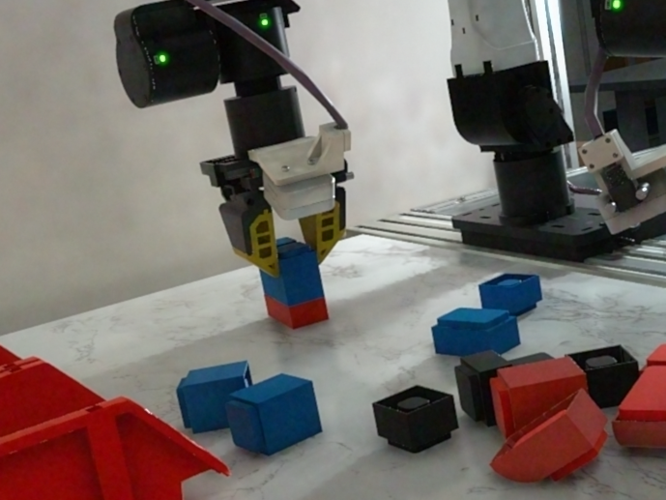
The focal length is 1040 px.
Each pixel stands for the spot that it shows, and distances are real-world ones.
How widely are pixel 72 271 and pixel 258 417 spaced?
0.583 metres

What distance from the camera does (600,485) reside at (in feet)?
1.541

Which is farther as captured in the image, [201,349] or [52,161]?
[52,161]

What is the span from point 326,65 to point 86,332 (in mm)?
442

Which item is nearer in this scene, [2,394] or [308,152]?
[2,394]

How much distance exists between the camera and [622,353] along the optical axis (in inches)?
22.47

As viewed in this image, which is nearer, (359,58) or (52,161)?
(52,161)

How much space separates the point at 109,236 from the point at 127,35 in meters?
0.409

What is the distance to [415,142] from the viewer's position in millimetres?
1271

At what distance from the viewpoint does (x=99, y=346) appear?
89.2 cm

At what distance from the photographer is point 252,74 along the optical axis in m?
0.775

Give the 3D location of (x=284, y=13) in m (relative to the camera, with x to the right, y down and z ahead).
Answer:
(-0.037, -0.180, 0.798)

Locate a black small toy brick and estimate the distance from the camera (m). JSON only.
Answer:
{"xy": [428, 423], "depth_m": 0.541}

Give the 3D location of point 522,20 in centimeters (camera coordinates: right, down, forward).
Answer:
(16.2, -19.6, 90.6)

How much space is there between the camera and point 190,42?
74.5 centimetres

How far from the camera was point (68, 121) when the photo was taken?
3.559 ft

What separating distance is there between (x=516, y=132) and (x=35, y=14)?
50.6cm

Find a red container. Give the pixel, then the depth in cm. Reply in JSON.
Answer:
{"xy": [45, 451], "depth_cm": 44.9}

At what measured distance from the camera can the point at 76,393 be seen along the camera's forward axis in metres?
0.562

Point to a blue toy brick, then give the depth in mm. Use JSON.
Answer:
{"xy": [304, 284], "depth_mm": 824}
